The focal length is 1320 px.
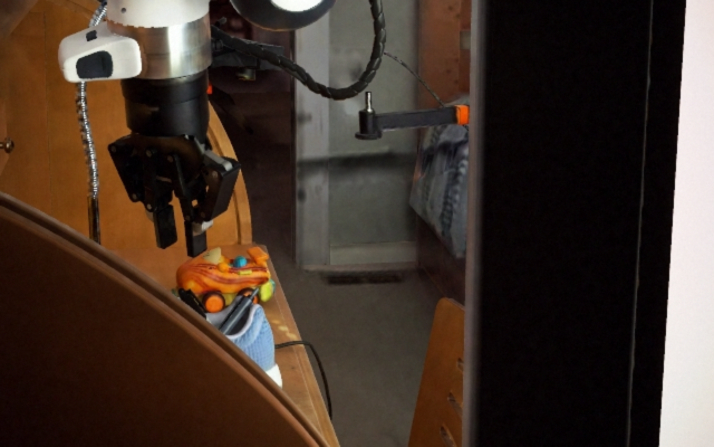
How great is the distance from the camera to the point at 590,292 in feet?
2.09

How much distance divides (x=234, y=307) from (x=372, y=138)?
1.826 ft

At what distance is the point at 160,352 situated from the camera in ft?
2.17

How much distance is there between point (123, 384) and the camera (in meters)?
0.66

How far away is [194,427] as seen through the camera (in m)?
0.67

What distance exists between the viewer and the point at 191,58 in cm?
111.0

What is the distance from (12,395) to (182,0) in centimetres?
51.2

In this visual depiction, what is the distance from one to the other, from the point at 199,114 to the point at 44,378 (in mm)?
517

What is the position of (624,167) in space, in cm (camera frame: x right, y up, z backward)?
(12.7, 2.7, -62.4)

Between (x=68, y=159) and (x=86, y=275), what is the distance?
1224 millimetres

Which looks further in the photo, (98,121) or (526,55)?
(98,121)

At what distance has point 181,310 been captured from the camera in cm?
67.0

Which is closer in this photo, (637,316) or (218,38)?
(637,316)

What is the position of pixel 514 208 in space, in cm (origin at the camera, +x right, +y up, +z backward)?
(7.4, 0.7, -62.1)

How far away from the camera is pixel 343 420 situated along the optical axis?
314.6cm

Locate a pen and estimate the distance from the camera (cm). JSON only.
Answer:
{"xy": [225, 330], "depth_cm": 127.7}

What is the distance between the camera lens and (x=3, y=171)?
1821 mm

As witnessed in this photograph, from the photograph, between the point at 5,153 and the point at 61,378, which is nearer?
the point at 61,378
